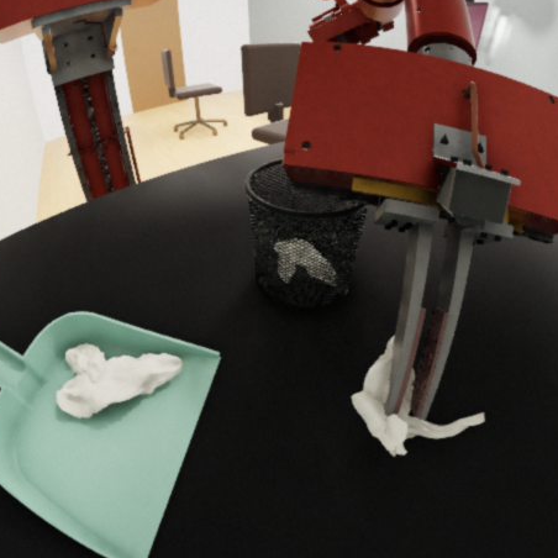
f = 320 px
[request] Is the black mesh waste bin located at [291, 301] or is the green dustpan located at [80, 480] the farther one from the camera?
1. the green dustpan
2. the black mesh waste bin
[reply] 2.
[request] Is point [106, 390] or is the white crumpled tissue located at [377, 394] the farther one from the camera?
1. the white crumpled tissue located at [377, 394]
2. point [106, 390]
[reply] 2.
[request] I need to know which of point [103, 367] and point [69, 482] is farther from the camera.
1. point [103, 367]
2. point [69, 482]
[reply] 1.
